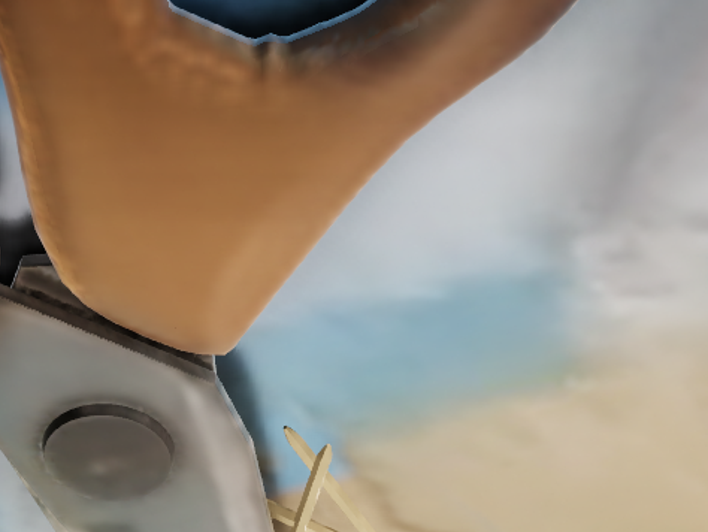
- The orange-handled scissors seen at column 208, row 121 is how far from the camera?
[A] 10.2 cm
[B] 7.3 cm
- A
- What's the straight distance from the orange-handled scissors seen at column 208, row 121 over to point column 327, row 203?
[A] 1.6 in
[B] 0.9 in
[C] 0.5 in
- C
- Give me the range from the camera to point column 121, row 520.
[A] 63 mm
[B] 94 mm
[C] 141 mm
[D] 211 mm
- C
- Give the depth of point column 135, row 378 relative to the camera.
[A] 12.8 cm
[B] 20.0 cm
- A
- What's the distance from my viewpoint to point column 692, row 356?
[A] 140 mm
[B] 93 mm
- A
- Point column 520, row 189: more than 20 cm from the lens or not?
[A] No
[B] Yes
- A
